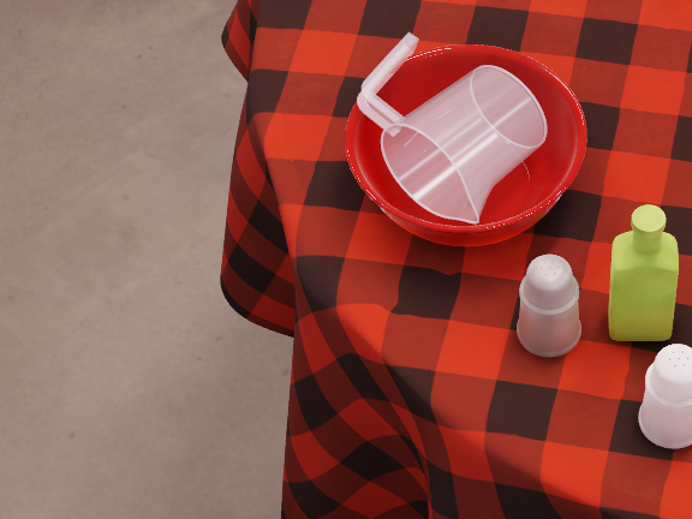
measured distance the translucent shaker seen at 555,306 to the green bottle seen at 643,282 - 0.2 ft.
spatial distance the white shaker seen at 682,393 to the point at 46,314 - 3.9 ft.
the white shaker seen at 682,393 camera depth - 4.1 ft.
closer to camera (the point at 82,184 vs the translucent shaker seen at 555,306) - The translucent shaker seen at 555,306.
